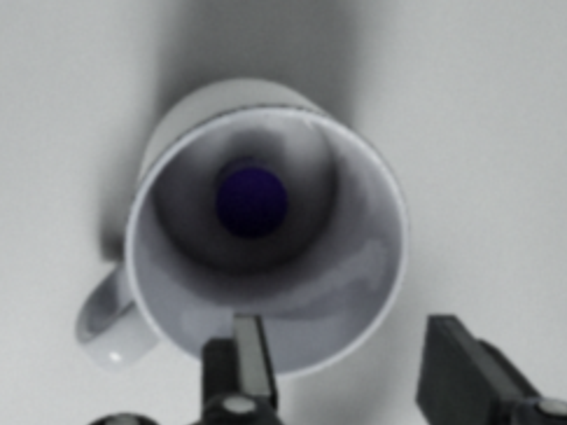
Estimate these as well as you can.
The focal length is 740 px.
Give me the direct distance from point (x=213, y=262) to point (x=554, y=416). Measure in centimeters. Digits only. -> 21.6
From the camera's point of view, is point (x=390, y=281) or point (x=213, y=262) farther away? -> point (x=213, y=262)
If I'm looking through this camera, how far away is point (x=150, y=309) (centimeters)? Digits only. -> 22.8
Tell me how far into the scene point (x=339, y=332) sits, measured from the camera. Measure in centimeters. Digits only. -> 24.7
